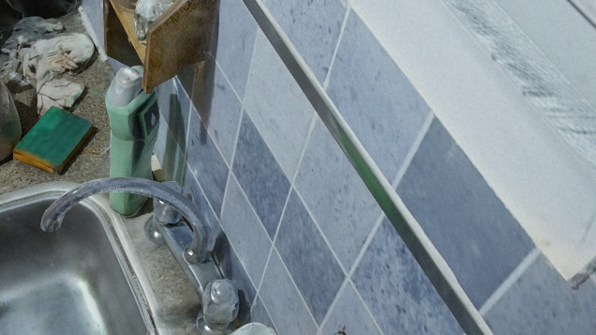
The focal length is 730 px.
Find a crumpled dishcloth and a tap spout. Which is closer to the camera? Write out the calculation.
Crumpled dishcloth: pixel (61, 58), depth ~ 118.0 cm
Tap spout: pixel (188, 210), depth ~ 86.6 cm
Depths: 86.6 < 118.0
Answer: tap spout
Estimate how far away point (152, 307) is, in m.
0.984
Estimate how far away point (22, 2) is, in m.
1.243
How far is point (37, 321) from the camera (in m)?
1.124
